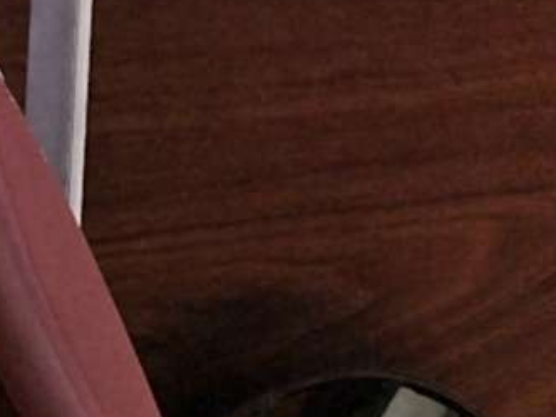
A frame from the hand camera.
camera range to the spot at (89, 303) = 4.1 inches
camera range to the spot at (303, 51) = 15.9 inches
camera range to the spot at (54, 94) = 7.5 inches
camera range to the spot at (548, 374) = 19.3 inches
